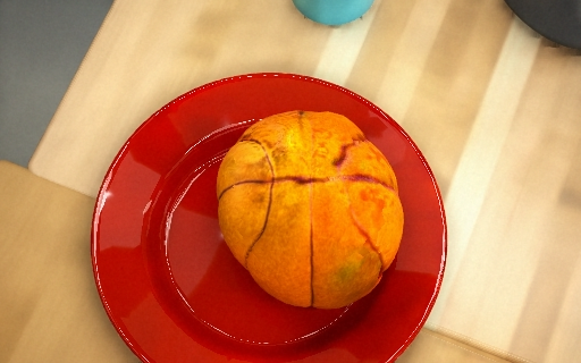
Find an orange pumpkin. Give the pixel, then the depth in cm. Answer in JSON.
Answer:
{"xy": [336, 235], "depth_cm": 72.8}

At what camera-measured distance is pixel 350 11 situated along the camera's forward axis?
0.887 metres

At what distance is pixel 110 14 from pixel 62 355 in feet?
0.923

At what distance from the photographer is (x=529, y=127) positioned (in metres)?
0.868

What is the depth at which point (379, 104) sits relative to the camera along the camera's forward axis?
2.876 ft

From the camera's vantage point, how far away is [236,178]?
0.743 meters

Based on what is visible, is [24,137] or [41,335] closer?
[41,335]

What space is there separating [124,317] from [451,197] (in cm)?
25.8

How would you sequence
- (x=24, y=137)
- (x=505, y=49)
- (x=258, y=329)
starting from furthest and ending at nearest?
(x=24, y=137), (x=505, y=49), (x=258, y=329)

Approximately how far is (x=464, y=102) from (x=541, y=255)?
0.443 ft

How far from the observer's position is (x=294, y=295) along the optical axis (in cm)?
75.2

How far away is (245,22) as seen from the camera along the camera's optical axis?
0.906 m

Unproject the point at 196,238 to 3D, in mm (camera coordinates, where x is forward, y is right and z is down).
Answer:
(833, -69, 42)

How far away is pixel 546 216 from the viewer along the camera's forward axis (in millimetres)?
840

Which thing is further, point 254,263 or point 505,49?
point 505,49

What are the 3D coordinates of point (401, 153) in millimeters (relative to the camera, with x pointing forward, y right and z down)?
(835, 82, -21)

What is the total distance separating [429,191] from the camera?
82.2cm

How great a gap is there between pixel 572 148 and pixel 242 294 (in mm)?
277
